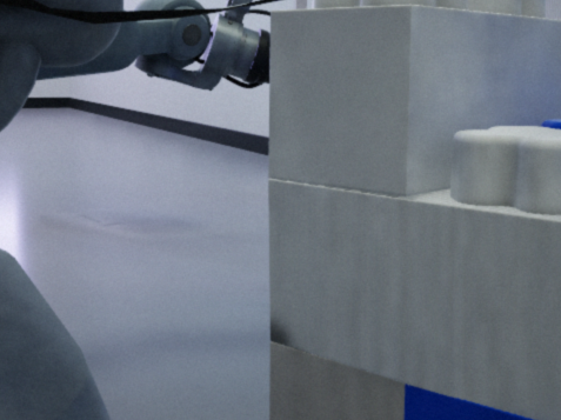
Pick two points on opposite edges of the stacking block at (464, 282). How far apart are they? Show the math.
True span ≈ 20.6 cm
Edges: (461, 399), (470, 130)
Apparent span = √((470 - 461)² + (399 - 130)²) = 269 px
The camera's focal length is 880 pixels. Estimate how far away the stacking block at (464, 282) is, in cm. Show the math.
Depth = focal length · true span / apparent span = 880 · 20.6 / 269 = 67.4 cm
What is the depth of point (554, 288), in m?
0.62
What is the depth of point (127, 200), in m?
2.46
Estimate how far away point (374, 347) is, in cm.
73.0
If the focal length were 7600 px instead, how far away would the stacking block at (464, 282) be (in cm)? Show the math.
Depth = focal length · true span / apparent span = 7600 · 20.6 / 269 = 582.0 cm
